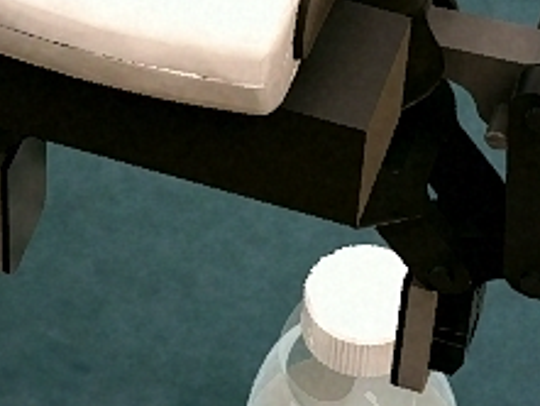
What's the z-distance of point (57, 84) from the camera?

61.0 cm.

what is distance of point (35, 218) to the camera

78.3 cm.

Is the distance from the camera to point (465, 270) smaller than the distance from the camera to point (40, 91)?

No.

If you stretched a string from point (465, 270) straight to point (98, 121), how long would it be?

13.0 cm.

Which is closest to the camera between point (255, 77) and point (436, 338)?

Point (255, 77).

